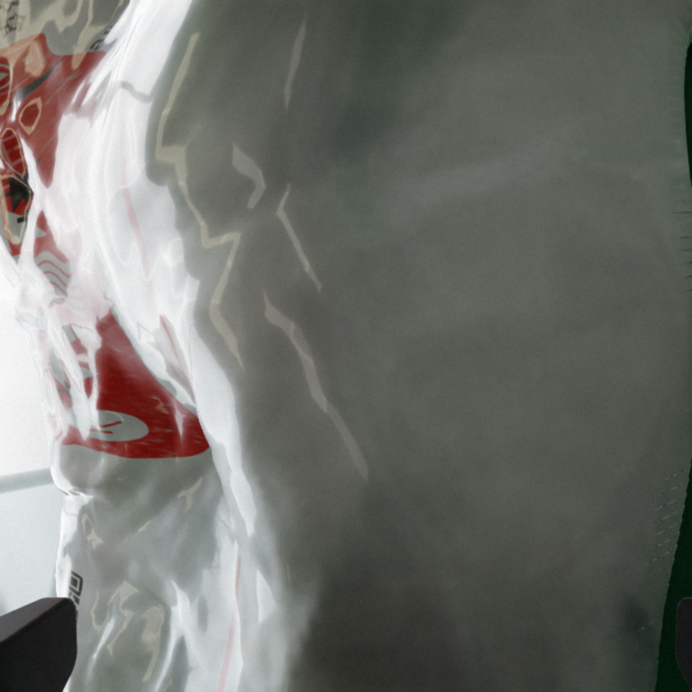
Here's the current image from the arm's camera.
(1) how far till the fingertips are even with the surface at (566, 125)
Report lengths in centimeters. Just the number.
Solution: 2
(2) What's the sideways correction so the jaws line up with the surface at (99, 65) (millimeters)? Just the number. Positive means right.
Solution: -62
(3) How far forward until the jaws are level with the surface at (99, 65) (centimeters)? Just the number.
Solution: 5
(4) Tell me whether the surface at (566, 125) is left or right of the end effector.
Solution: right
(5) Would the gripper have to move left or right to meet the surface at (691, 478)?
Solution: right
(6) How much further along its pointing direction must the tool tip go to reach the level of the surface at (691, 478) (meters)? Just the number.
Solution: 0.04
